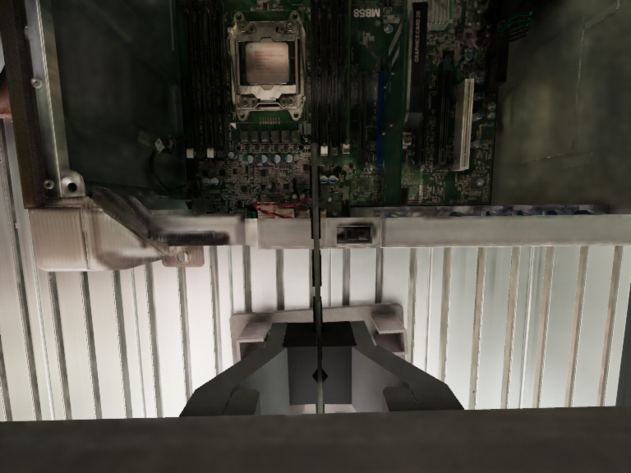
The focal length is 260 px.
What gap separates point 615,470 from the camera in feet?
0.095

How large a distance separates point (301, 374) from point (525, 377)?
0.389m

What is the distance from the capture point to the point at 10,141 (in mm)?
301

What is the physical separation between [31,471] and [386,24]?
348 mm

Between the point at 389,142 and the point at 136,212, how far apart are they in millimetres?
204

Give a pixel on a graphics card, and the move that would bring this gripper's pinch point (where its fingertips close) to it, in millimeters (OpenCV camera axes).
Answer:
(403, 105), offset (67, -137, 112)

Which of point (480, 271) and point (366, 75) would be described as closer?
point (366, 75)

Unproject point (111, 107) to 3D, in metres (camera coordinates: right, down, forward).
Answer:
(-0.147, -0.093, 0.188)

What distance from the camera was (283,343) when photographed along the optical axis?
0.073 meters

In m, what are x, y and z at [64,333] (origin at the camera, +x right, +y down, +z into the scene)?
(-0.312, 0.121, 0.325)

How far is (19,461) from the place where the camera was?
3.2cm

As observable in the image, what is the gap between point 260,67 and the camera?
261 millimetres

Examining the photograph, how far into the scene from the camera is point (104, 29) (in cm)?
18.2

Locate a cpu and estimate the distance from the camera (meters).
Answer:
(265, 56), 0.259 meters

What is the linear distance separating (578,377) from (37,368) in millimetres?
676

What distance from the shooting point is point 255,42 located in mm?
260

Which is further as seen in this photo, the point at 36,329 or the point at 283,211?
the point at 36,329

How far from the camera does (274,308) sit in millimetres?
318

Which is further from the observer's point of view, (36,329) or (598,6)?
(36,329)
